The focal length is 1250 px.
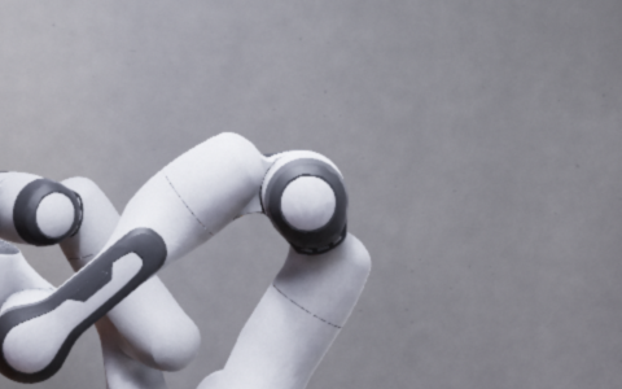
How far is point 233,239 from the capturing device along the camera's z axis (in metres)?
2.677

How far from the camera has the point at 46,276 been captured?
2.553m

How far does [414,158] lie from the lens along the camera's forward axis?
9.155ft

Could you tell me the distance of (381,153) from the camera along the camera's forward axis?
9.066ft

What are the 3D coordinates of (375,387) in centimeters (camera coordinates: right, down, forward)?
(14.6, 43.9, 283.5)

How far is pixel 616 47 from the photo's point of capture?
2.916 meters

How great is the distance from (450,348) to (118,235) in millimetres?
1483

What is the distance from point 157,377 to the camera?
84.23 inches

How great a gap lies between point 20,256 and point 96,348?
104.1cm

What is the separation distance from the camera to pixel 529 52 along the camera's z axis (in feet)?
9.339

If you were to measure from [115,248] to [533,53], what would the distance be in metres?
1.561

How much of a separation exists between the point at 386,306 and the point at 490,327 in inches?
10.55

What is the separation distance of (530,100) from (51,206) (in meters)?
1.371

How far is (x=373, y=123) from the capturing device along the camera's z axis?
274.8 cm

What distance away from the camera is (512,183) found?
2878 millimetres

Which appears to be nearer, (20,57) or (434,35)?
(20,57)

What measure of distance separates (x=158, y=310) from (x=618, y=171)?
1371 mm

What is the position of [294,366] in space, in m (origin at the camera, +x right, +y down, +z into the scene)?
(-0.021, 0.221, 1.599)

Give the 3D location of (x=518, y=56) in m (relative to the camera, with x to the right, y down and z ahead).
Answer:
(0.462, -0.306, 2.840)
